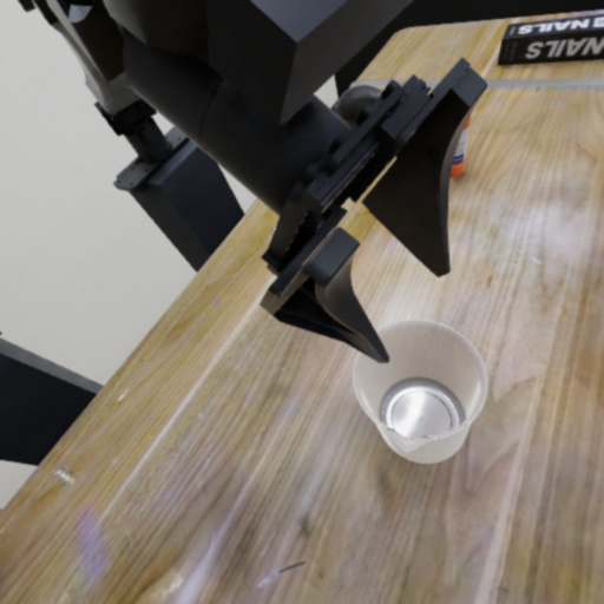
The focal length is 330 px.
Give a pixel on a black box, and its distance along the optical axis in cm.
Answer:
(556, 39), 46.9 cm

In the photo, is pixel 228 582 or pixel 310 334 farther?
pixel 310 334

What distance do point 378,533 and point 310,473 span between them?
2.52 inches

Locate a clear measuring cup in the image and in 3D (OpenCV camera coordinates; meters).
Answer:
(412, 387), at (0.095, 0.074, 0.286)

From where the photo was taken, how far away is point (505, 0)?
1.406m

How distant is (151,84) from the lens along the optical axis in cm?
15.4

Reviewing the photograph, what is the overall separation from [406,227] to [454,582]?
9.22 inches

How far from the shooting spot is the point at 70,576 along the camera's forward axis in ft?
0.916

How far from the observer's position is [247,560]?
25.2 centimetres

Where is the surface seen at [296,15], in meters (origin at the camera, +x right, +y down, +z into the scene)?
(-0.001, -0.060, 0.070)

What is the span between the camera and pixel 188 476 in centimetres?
29.9

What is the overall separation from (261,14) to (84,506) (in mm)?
398

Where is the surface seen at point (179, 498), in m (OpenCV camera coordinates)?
(-0.107, 0.172, 0.290)

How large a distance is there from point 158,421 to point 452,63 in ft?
2.307

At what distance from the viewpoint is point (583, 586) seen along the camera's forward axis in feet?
0.654

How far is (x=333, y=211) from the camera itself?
174 millimetres

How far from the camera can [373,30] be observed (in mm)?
101

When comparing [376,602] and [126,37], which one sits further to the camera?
[376,602]

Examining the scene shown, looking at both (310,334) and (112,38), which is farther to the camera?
(310,334)
